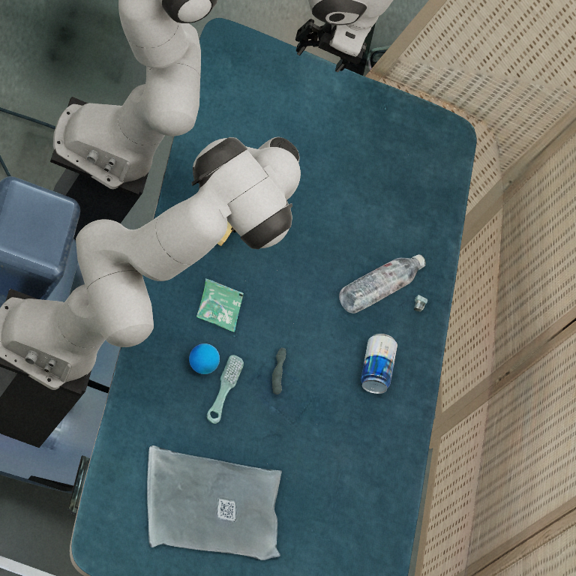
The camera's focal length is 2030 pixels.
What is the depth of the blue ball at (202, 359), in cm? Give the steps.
Actual span ≈ 6.4 cm
Edges: (193, 369), (215, 348)
Apparent span = √((215 − 193)² + (369 − 348)²) = 30 px
Depth = focal length × actual span / apparent span = 2030 × 6.4 / 30 = 433.1 cm
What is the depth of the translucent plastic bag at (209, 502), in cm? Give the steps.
Actual span ≈ 27.5 cm
Edges: (147, 495), (274, 510)
Apparent span = √((274 − 147)² + (510 − 495)²) = 128 px
Depth = focal length × actual span / apparent span = 2030 × 27.5 / 128 = 436.1 cm
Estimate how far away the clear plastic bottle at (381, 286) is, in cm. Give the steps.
Actual span ≈ 6.4 cm
Edges: (373, 270), (387, 296)
Apparent span = √((387 − 373)² + (296 − 270)²) = 30 px
Depth = focal length × actual span / apparent span = 2030 × 6.4 / 30 = 433.1 cm
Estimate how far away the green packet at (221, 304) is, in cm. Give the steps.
Actual span ≈ 8.7 cm
Edges: (201, 300), (239, 309)
Apparent span = √((239 − 201)² + (309 − 300)²) = 39 px
Depth = focal length × actual span / apparent span = 2030 × 8.7 / 39 = 452.8 cm
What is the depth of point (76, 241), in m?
3.91
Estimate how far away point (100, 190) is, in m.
4.44
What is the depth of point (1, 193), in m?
4.26
